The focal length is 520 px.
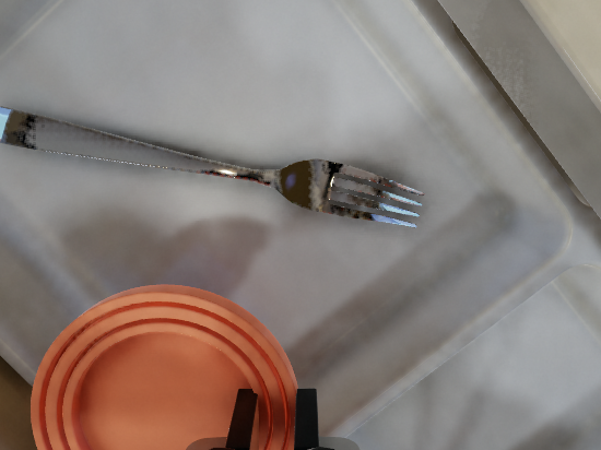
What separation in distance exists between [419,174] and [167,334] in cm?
14.3

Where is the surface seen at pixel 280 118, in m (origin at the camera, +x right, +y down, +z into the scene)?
(-0.010, -0.051, 0.249)

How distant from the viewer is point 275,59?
24.3cm

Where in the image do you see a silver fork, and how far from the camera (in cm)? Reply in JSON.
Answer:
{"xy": [50, 133], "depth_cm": 24.3}

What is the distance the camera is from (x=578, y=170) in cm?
12.3

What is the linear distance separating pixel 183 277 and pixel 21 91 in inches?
4.58

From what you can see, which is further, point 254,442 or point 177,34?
point 177,34

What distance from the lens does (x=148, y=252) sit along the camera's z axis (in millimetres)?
260

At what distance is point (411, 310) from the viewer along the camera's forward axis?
0.844 ft

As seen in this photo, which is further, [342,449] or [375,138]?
[375,138]

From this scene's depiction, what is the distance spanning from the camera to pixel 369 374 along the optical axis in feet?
0.785

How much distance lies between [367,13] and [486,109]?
0.072m

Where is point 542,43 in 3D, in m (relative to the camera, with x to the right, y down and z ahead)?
(0.045, -0.034, 0.096)

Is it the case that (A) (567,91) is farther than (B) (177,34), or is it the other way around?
(B) (177,34)

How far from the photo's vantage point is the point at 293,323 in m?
0.268

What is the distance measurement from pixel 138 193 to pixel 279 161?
0.071 metres

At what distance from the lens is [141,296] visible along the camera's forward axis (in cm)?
17.1

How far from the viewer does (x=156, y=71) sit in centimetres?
24.4
